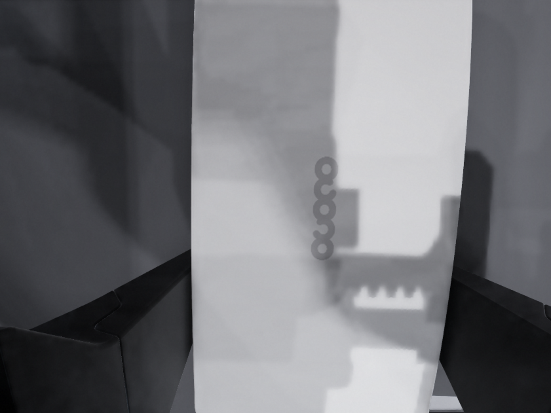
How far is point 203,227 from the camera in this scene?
0.279 feet

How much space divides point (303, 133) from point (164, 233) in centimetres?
7.9

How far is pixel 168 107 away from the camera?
0.440 feet

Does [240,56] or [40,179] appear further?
[40,179]

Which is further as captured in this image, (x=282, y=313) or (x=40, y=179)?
(x=40, y=179)

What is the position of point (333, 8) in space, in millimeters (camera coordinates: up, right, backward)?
(42, 12, -82)

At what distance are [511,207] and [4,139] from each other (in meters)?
0.183

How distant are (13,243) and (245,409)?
0.106 meters

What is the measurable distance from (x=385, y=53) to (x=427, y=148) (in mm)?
22

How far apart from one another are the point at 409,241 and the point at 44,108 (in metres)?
0.128

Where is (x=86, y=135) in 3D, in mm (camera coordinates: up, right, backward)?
(25, -67, -135)

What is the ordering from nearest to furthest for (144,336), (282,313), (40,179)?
(144,336) → (282,313) → (40,179)

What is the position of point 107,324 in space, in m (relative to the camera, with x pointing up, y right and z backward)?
(-0.019, -0.027, -0.061)

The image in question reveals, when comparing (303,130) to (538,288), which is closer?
(303,130)

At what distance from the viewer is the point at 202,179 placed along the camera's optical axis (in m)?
0.083

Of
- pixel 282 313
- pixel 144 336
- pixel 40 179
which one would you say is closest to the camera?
pixel 144 336

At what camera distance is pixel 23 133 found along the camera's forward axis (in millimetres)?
135

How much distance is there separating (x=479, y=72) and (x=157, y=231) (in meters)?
0.127

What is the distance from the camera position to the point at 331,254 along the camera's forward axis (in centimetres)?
8.6

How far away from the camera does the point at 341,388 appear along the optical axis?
95 mm

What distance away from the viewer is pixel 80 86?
13.3 centimetres

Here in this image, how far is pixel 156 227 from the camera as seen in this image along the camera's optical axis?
14.0 centimetres

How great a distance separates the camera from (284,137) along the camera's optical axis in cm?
8.3
